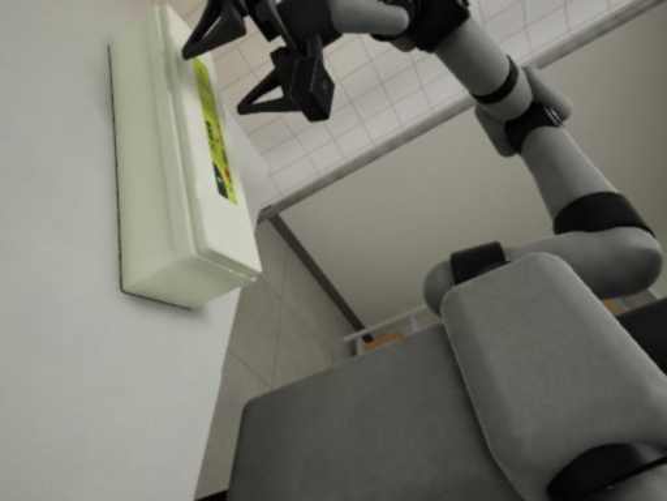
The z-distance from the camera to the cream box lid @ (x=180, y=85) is 0.392 meters.
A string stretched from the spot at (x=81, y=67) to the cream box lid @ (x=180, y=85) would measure 0.117 meters.
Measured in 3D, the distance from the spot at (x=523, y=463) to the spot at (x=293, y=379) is 1.867 meters.
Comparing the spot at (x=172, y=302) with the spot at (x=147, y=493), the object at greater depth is the spot at (x=172, y=302).
